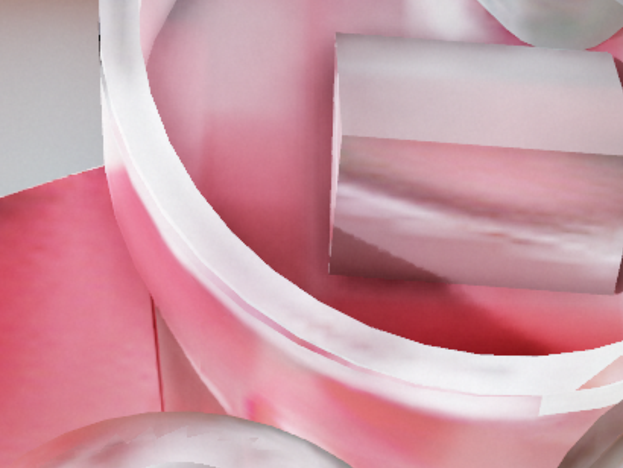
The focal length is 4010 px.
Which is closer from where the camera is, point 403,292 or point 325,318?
point 325,318

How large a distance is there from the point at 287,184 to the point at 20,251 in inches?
1.43

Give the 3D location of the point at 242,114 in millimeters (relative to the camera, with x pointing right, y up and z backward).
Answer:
(-9, 16, -528)

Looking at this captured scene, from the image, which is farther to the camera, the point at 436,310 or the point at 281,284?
the point at 436,310

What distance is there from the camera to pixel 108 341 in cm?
50.9

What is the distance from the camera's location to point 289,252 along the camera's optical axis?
0.52 metres

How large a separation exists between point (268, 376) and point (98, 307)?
2.8cm

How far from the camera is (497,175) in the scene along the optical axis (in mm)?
493

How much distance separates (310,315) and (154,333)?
3.4 cm

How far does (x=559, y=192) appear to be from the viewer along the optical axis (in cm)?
49.6

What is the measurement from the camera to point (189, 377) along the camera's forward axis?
0.52 m

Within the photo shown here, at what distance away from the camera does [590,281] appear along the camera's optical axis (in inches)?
20.23

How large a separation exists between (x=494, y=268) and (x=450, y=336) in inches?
0.41

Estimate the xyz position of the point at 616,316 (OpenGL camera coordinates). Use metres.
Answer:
(0.039, -0.011, -0.515)

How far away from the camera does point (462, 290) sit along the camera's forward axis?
0.52 meters

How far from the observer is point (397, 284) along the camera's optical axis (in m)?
0.52

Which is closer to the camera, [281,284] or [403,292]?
[281,284]

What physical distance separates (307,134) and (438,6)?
0.086 ft

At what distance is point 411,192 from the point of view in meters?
0.50

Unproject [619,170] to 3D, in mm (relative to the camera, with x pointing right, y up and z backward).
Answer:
(38, 8, -490)

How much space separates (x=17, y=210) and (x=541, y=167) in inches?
2.81
